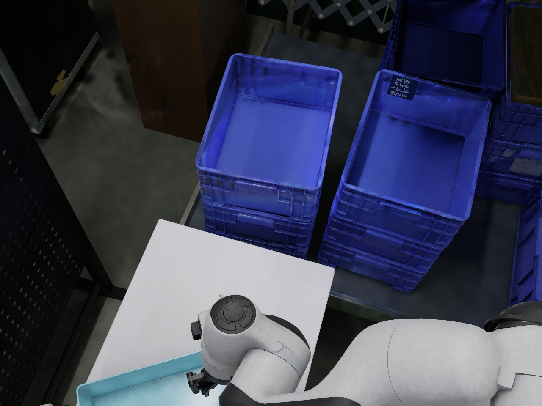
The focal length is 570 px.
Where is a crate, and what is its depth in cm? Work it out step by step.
Location: (269, 154)
Opposite edges: (252, 209), (280, 59)
Size in the image = sqrt((280 - 252)^2 + (209 - 59)^2) = 153 px
True size ≈ 43.3 cm
Distance from the camera = focal length * true size / size in the image = 570 * 43.3 / 153 = 161.3 cm
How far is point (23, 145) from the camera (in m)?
1.335
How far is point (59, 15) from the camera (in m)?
2.342
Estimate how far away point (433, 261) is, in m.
1.562
